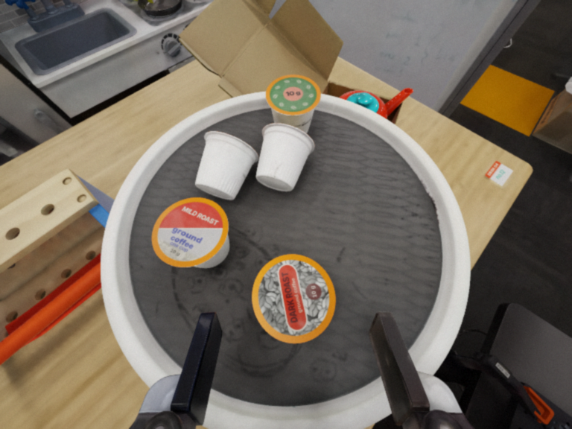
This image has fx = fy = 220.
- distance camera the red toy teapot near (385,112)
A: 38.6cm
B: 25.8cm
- A
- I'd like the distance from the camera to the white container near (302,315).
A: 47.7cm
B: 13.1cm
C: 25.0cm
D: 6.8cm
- B
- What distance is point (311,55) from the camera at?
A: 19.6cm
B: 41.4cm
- B
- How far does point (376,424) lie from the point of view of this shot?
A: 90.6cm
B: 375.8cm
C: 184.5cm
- A
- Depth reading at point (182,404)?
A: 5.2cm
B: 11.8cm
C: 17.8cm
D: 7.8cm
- D
